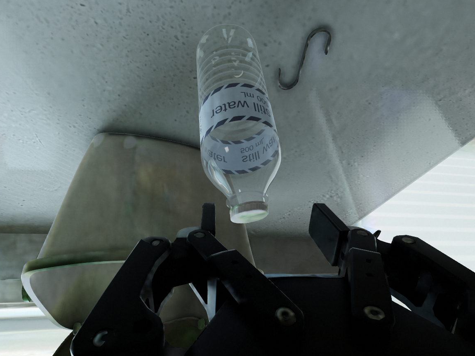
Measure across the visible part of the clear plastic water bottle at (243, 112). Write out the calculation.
True span ≈ 5.7 cm
Endpoints: (199, 121), (271, 108)
Apparent span = √((271 − 199)² + (121 − 108)²) = 73 px
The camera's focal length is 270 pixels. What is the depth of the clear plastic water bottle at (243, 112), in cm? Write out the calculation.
Distance = focal length × true span ÷ apparent span = 270 × 5.7 ÷ 73 = 21.1 cm
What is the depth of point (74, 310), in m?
0.377
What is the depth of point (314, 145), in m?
0.424
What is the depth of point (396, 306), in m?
0.090
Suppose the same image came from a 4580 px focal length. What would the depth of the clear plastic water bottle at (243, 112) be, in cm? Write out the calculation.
Distance = focal length × true span ÷ apparent span = 4580 × 5.7 ÷ 73 = 357.6 cm
